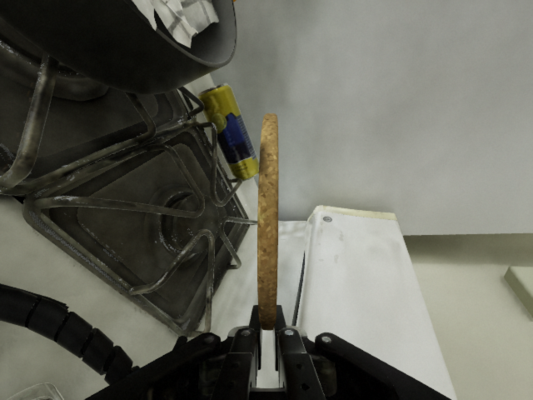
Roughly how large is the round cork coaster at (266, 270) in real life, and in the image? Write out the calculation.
Physical size ≈ 13.4 cm
Edges: (266, 329), (268, 113)
Size in the image = √((268 - 266)² + (329 - 113)²) = 216 px
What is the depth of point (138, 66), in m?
0.122
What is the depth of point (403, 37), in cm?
24.9
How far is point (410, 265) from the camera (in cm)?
28.1
